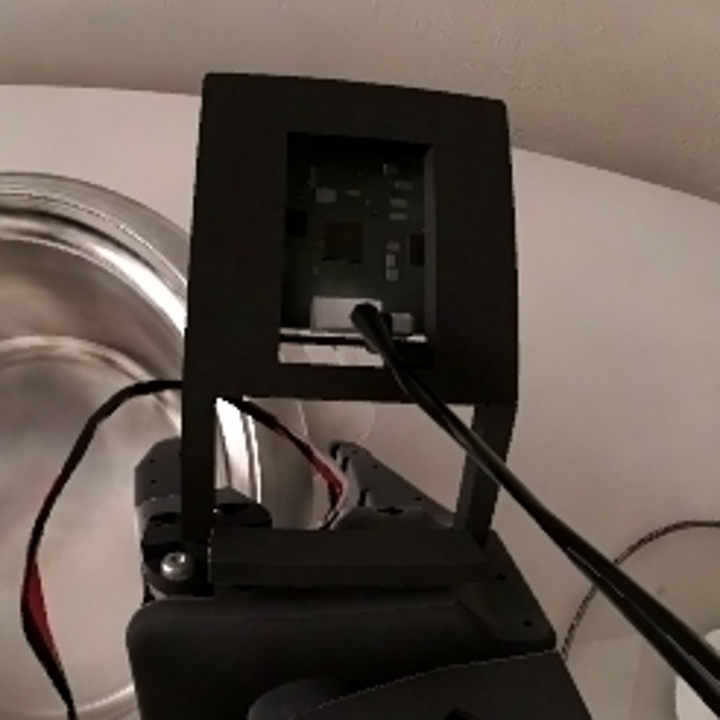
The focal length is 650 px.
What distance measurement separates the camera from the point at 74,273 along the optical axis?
0.214 meters

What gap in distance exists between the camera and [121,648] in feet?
0.745

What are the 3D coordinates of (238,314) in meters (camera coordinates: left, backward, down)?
(0.016, -0.085, -0.006)

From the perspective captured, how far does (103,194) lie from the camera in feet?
0.626

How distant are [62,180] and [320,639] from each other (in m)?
0.172

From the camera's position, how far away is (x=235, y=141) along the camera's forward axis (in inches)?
3.46

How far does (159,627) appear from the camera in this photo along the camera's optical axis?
81 millimetres

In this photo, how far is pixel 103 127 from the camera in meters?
0.421

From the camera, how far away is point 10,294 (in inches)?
9.08

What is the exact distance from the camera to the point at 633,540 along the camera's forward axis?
1.139 ft

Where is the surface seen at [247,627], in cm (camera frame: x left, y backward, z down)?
(1.5, -8.2, 3.6)

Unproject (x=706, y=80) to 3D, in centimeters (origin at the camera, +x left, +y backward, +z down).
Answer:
(-25.6, -39.8, -19.8)

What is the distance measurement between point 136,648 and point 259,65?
467mm

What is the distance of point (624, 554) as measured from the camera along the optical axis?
340 mm

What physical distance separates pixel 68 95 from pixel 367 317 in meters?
0.452
